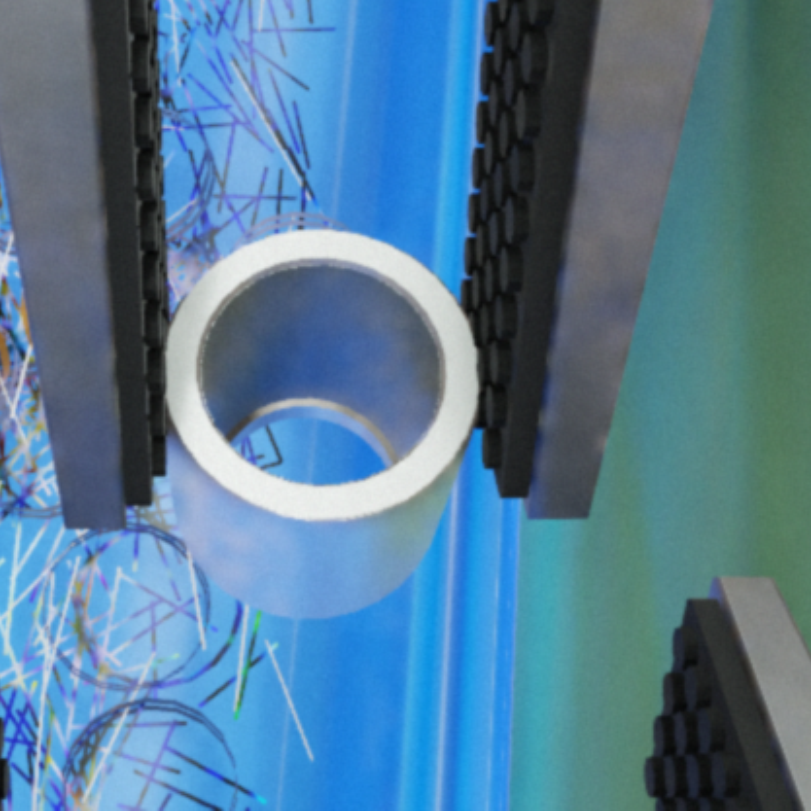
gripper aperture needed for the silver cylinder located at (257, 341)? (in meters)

About 0.023 meters

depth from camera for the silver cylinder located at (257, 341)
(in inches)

About 5.2 inches

